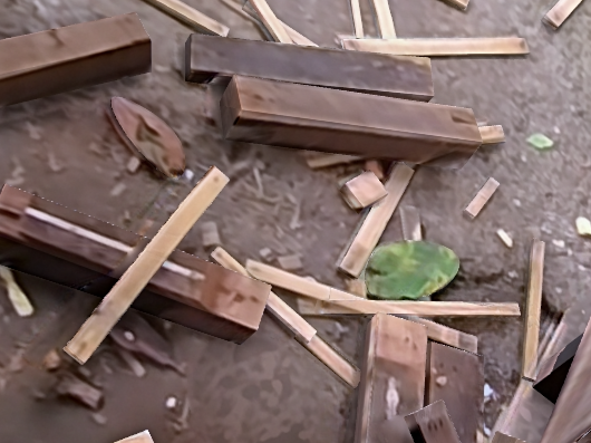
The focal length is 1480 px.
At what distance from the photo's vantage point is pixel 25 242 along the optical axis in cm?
139.5

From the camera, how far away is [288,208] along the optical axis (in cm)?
161.6

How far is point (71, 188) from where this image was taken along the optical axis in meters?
1.504

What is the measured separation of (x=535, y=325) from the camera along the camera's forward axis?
66.33 inches

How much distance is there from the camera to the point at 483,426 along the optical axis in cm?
153.7

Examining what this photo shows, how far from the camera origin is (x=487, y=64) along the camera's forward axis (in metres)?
1.876

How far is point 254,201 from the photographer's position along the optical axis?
160.0 centimetres

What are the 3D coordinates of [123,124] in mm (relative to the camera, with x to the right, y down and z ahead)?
(-182, -103, 1565)

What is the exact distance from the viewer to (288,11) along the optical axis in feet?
5.807

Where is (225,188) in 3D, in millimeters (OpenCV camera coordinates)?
(-75, -36, 1592)

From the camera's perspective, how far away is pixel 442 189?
1729 millimetres
